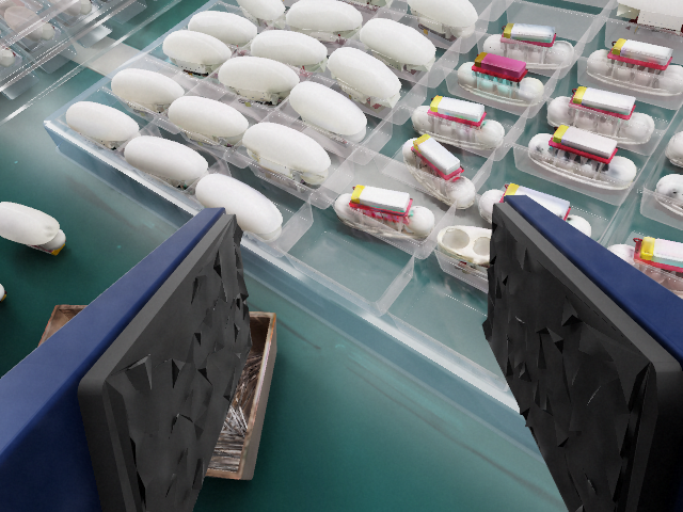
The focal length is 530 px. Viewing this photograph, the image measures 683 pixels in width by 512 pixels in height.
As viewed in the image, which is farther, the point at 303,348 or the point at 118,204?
the point at 118,204

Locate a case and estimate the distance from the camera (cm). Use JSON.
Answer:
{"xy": [267, 138], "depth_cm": 31.3}

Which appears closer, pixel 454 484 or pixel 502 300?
pixel 502 300

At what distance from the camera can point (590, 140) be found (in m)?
0.286

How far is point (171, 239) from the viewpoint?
73 mm

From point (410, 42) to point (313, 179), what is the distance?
11.8 centimetres

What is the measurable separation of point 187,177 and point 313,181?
7.8cm

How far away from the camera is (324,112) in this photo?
12.75 inches

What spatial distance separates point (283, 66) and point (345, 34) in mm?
66

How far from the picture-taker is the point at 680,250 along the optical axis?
0.793ft

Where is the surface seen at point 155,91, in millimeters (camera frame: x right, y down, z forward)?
(-130, -115, 369)

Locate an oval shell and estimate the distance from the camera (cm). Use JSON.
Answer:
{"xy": [33, 221], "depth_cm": 33.4}

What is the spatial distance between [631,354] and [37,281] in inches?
15.10

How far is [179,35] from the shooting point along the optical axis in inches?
15.57

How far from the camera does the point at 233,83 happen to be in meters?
0.369

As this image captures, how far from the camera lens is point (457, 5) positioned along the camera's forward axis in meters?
0.360

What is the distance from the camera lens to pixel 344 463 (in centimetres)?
24.7

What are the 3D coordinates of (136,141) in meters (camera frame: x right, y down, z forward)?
(-0.129, -0.072, 0.331)
